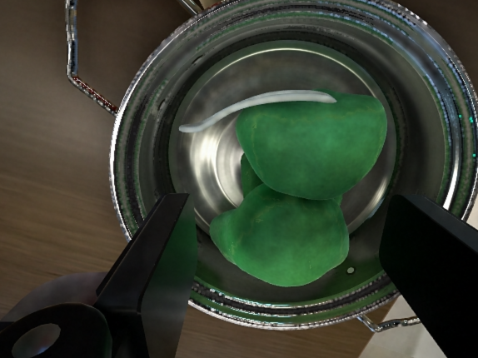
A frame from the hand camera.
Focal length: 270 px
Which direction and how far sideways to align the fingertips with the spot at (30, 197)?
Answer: 9.9 cm to the left
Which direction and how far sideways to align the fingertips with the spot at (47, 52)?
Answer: 7.7 cm to the left
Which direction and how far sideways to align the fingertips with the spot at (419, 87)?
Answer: 3.5 cm to the right
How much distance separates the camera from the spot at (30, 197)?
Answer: 11.0 cm
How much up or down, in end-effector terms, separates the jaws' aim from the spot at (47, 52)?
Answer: 4.6 cm up
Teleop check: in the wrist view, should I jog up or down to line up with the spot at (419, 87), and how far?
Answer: 3.6 cm up
